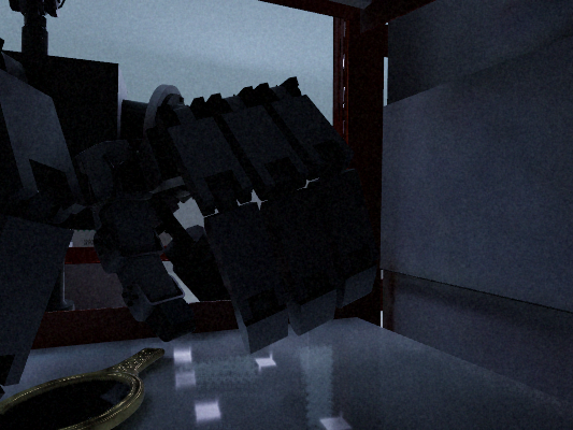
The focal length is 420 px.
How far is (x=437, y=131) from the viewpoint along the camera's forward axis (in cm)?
42.1

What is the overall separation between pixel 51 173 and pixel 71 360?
190 millimetres

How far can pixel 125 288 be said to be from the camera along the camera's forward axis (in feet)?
1.017

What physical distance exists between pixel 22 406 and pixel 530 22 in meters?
0.432

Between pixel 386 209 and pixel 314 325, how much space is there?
27.3 cm

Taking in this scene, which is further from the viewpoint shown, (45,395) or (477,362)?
(477,362)

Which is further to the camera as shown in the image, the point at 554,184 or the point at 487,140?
the point at 487,140

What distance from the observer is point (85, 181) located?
71.0 cm

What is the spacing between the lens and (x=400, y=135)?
18.73 inches

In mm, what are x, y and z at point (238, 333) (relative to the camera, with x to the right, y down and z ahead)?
(-41, 102, 366)

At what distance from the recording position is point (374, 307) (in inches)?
21.13

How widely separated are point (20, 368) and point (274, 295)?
0.115 meters

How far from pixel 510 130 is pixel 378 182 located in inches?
8.03

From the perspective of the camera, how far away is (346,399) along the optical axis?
0.230 meters

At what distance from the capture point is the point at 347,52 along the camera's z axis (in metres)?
0.507

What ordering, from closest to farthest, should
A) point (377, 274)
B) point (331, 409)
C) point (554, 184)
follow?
point (331, 409) < point (554, 184) < point (377, 274)

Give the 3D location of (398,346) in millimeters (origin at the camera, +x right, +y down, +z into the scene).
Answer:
(87, 103, 326)

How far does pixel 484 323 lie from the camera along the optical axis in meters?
0.365

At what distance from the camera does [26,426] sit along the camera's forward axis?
0.191 m

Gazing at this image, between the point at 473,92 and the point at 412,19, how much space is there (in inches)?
6.04

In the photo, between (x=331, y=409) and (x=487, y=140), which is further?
(x=487, y=140)

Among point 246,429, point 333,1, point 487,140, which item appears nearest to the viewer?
point 246,429

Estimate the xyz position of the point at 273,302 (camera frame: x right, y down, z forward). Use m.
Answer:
(-0.007, 0.049, 0.238)
